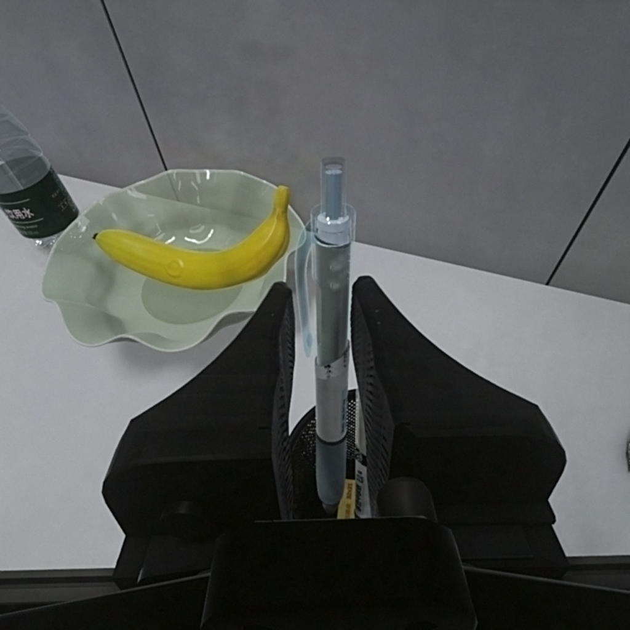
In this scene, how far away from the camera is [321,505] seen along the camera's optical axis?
0.268m

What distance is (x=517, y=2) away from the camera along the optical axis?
23.9 centimetres

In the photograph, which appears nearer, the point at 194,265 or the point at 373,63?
the point at 373,63

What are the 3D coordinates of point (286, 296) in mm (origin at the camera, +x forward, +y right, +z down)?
(108, -7, -5)

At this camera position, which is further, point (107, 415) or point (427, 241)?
point (427, 241)

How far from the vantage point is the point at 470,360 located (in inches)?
12.99

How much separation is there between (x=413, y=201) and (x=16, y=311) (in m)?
0.380

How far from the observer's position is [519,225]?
343 mm

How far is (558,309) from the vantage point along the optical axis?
355 mm

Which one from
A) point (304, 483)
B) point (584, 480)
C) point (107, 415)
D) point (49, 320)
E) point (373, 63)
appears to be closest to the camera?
point (304, 483)

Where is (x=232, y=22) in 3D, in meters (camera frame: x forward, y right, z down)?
(0.307, -0.061, -0.216)

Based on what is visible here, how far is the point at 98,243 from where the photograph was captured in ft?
1.249

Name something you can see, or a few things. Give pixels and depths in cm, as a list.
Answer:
- yellow banana (192, 271): 36.0 cm
- blue-grey grip pen (331, 357): 12.3 cm

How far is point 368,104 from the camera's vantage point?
12.41 inches

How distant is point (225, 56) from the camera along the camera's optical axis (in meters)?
0.330

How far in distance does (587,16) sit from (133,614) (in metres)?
0.322

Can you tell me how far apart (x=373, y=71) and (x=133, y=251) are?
0.801 ft

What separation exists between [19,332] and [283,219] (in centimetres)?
25.9
